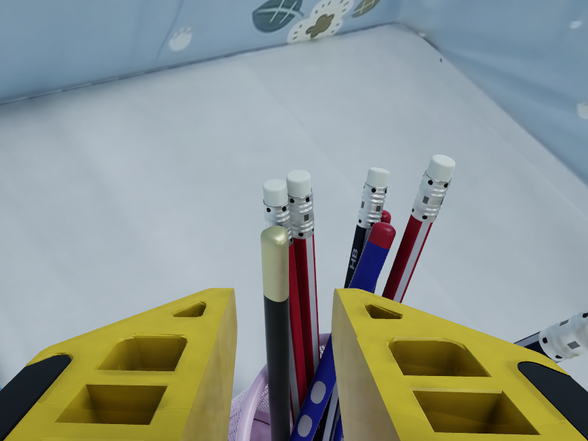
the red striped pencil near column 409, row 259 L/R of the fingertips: right
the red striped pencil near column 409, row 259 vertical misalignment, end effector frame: down by 23 mm
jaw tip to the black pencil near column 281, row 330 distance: 40 mm
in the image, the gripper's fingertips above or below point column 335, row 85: below
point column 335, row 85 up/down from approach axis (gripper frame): down by 91 mm
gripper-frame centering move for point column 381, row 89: right by 113 mm, down by 106 mm
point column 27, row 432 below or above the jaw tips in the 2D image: below
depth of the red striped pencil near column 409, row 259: 146 mm
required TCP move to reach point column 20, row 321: left by 118 mm, down by 101 mm, forward by 82 mm
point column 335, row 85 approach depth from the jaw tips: 386 mm
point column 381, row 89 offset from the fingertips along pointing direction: 419 mm
